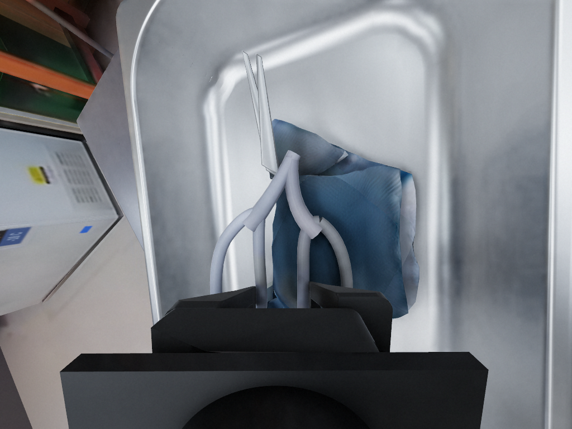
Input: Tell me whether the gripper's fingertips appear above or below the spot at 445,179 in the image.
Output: below
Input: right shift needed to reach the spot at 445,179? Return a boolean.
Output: true
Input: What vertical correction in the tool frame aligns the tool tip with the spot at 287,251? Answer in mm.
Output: up 22mm
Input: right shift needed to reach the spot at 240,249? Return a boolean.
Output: false
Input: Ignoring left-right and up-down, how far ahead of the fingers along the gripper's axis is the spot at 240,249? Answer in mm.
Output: 87mm
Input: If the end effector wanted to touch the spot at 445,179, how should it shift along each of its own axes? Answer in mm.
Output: right 117mm, up 79mm, forward 15mm
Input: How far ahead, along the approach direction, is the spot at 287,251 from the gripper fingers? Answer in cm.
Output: 2.7cm
